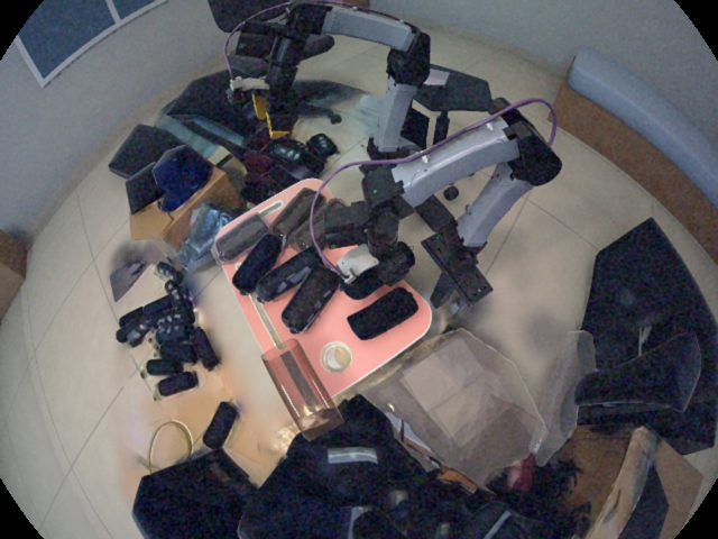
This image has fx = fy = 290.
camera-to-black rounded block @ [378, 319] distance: 60.2 cm.
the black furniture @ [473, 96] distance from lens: 73.2 cm.
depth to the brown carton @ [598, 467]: 43.1 cm.
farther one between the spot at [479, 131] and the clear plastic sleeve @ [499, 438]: The clear plastic sleeve @ [499, 438].
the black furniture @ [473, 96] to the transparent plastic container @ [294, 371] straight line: 91.5 cm.
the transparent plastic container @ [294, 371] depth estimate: 54.7 cm.
